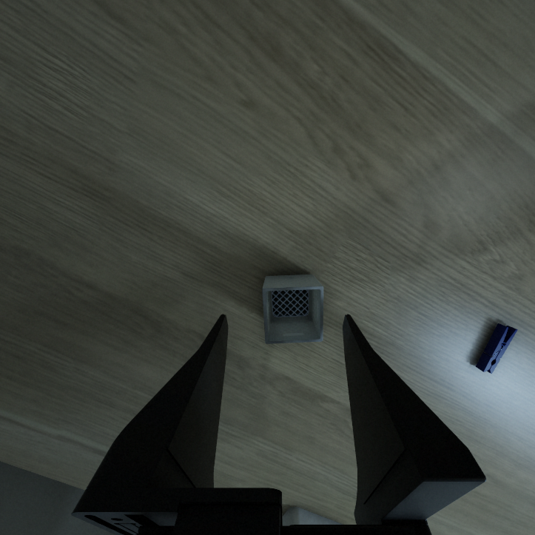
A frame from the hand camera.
Between the white crate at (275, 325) and the blue peg, the closer to the fingers is the white crate.
The fingertips would draw level with point (328, 0) after a forward move of 10.4 cm.
Measured left/right from the fingertips, point (328, 0) sits 2.7 cm right.
In the gripper's forward direction, the gap from the tips to point (70, 74) measures 8.6 cm.
Distance from the fingertips to point (294, 345): 6.0 cm.
Lining my fingers up with point (70, 74) takes a sideways move of 13.7 cm left.
